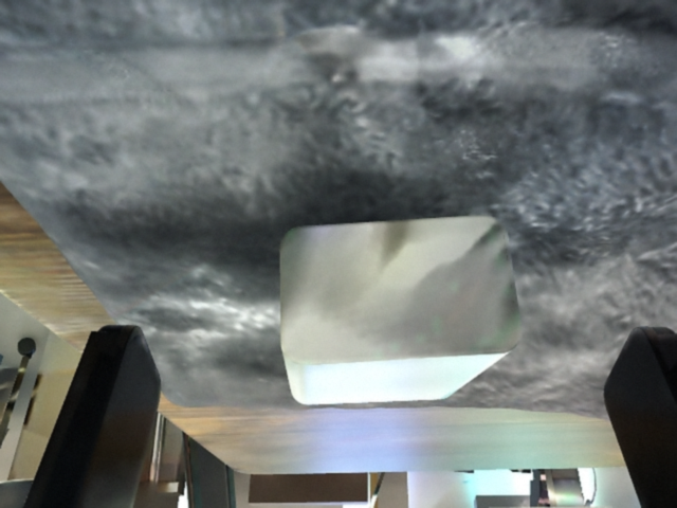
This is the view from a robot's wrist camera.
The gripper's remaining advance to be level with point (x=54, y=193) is 0.8 centimeters.
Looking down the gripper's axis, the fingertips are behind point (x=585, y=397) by 1.6 centimeters.
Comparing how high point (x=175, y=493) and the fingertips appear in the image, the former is lower.
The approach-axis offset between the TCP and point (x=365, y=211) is 1.0 centimeters.
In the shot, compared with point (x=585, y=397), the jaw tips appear higher.
